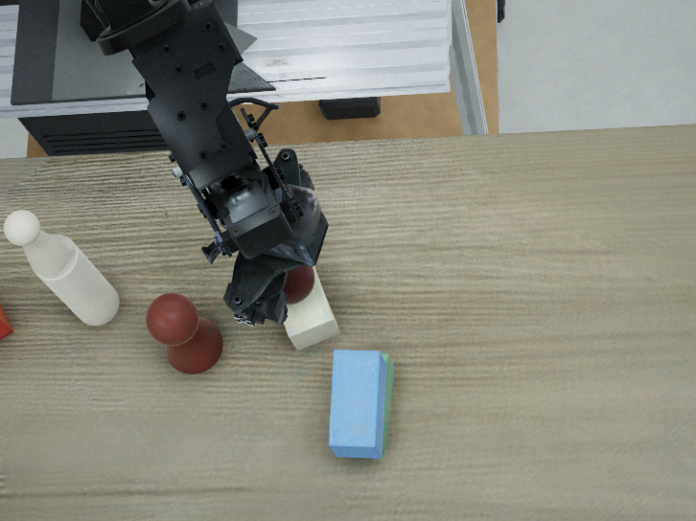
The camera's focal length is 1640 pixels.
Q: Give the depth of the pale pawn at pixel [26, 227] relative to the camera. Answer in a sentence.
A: The camera's distance to the pale pawn at pixel [26, 227] comes out to 0.933 metres.
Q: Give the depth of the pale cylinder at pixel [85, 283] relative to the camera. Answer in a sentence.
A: The camera's distance to the pale cylinder at pixel [85, 283] comes out to 1.009 metres.
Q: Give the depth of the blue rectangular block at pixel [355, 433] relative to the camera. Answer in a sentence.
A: The camera's distance to the blue rectangular block at pixel [355, 433] comes out to 0.954 metres.
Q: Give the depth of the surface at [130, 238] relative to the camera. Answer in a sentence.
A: The camera's distance to the surface at [130, 238] comes out to 1.084 metres.
